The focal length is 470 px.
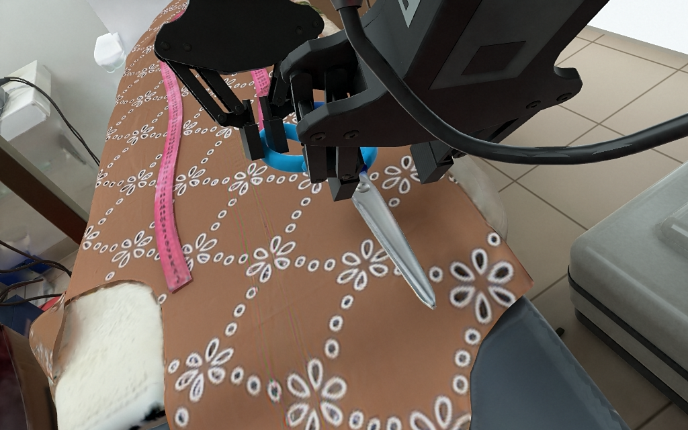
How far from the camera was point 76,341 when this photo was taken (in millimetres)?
329

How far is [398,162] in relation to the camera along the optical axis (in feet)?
1.12

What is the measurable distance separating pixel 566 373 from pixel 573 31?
0.555 feet

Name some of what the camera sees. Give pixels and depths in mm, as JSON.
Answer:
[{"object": "pink measuring tape", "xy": [171, 254], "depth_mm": 358}, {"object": "blue handled scissors", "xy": [368, 207], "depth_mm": 231}]

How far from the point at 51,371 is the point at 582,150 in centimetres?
35.2

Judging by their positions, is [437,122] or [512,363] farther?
[512,363]

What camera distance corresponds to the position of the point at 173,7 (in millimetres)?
945

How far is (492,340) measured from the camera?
0.24 meters

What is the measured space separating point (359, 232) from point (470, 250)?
7.5 centimetres

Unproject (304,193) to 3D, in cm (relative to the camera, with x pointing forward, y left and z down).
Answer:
(35.6, 3.0, -1.6)

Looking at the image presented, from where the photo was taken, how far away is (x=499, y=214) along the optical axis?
280 millimetres

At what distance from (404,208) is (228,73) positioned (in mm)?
136

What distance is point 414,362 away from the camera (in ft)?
0.81

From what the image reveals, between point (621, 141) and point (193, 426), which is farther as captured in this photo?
point (193, 426)

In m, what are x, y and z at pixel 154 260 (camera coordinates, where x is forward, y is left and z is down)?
(0.365, 0.148, 0.035)

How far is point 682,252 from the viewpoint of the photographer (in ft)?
2.75

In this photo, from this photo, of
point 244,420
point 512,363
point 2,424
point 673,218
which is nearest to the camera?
point 512,363

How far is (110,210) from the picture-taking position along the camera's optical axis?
1.465 feet
